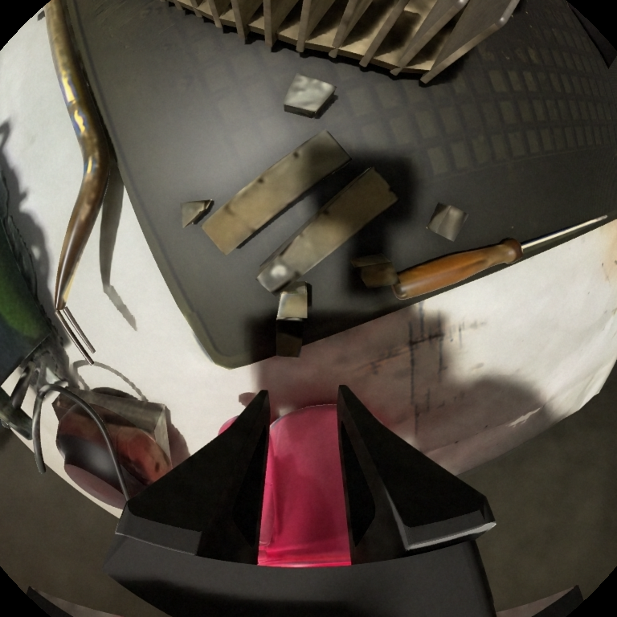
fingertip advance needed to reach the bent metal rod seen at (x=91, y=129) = 0.034 metres.
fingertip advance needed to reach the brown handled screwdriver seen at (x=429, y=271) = 0.036 metres.
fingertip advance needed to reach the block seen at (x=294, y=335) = 0.036 metres.
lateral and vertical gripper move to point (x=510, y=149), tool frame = 0.114 metres to the right, 0.115 metres up.
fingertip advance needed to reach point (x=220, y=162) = 0.046 metres.
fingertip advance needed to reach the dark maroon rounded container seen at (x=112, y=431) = 0.008 metres.
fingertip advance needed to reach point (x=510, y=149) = 0.049 metres.
